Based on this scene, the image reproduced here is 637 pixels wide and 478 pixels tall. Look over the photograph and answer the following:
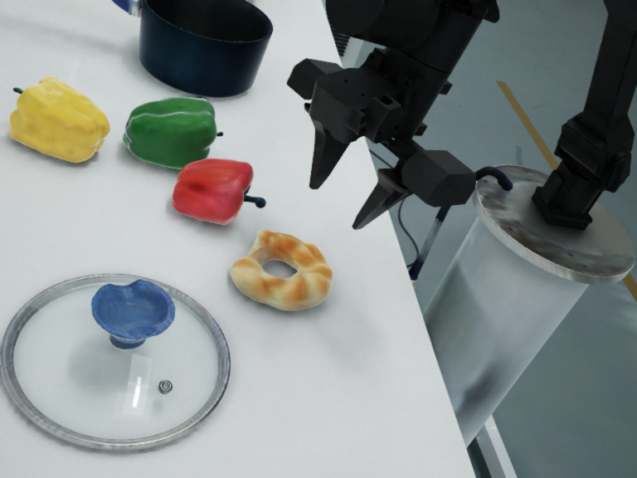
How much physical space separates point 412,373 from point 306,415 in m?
0.122

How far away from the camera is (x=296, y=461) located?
1.732 feet

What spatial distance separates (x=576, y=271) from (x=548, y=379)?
1.062 metres

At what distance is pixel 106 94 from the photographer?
83.9 centimetres

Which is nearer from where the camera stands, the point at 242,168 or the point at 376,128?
the point at 376,128

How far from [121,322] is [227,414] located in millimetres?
109

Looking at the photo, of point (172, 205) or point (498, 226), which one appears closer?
point (172, 205)

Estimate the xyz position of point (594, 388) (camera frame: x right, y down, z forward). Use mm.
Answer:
(742, 403, 1880)

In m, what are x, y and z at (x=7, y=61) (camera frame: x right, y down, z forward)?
(-0.368, -0.209, 0.827)

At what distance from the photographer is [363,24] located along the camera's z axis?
18.78 inches

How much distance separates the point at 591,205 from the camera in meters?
0.953

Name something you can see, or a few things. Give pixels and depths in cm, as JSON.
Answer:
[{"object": "green bell pepper", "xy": [182, 132], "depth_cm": 71.9}, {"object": "yellow bell pepper", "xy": [49, 119], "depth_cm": 68.2}, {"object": "clear glass lid", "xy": [110, 374], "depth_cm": 51.0}, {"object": "donut", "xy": [292, 250], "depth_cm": 68.4}, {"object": "red bell pepper", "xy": [225, 191], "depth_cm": 67.2}]

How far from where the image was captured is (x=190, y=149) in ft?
2.415

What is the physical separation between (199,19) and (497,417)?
46.55 inches

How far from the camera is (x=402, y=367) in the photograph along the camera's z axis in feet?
2.098

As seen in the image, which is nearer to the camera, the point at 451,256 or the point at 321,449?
the point at 321,449

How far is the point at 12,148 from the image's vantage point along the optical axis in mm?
707

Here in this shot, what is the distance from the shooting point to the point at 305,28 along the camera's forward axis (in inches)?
46.78
